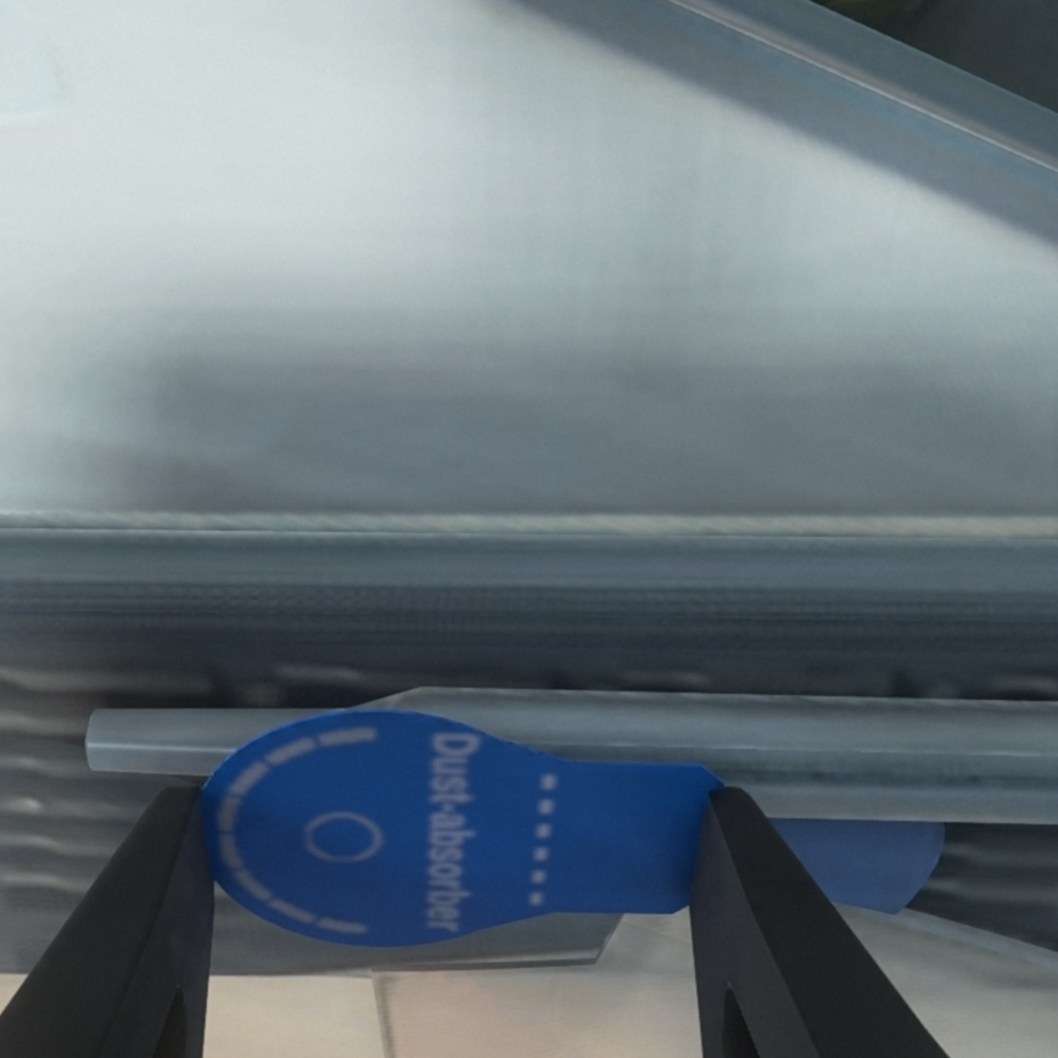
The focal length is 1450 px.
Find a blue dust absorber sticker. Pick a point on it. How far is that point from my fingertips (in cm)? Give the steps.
Where the fingertips would meet: pixel (451, 833), depth ≈ 12.0 cm
Blue dust absorber sticker: pixel (363, 802), depth ≈ 11.5 cm
Forward = object depth − fingertip depth = 11.5 − 12.0 = -0.5 cm
Right of the fingertips ≈ -0.7 cm
Down from the fingertips ≈ -0.4 cm
Distance = √(forward² + right² + down²) = √((-0.5)² + (-0.7)² + (-0.4)²) = 0.9 cm
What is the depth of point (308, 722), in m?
0.109
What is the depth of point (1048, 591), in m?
0.145
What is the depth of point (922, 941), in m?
0.169
